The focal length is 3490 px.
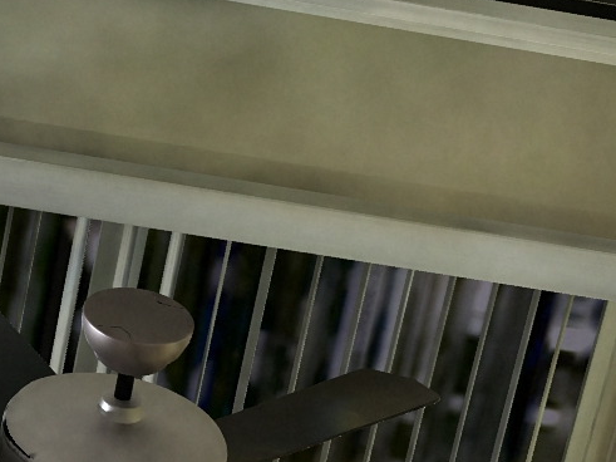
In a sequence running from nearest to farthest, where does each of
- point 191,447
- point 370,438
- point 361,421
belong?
point 191,447, point 361,421, point 370,438

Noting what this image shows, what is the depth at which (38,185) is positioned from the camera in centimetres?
558.4

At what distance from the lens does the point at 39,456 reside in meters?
4.38

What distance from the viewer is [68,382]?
4.53m

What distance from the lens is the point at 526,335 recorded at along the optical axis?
5886 mm

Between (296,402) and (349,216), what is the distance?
80.5cm

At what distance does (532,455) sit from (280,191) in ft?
2.27

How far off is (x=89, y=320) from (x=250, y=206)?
4.174 ft

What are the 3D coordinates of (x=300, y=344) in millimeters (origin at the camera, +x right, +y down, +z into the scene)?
(-13, 191, 5895)

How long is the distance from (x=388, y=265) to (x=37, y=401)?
130.8cm

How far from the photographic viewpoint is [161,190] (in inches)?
220.47

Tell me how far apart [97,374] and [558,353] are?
1.47 m

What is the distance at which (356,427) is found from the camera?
4.81m

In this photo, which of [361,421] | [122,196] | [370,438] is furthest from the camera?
[370,438]

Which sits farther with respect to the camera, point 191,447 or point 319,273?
point 319,273

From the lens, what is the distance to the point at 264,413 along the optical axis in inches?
190.02

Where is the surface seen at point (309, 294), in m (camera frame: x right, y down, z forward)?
(0.002, 0.106, 5.863)

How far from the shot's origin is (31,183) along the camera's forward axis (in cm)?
558.2

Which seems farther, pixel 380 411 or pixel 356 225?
pixel 356 225

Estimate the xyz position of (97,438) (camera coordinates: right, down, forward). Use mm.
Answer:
(-266, 262, 4410)

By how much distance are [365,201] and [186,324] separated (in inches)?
51.44

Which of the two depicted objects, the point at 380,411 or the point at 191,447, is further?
the point at 380,411

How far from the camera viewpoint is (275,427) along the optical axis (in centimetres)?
478.2
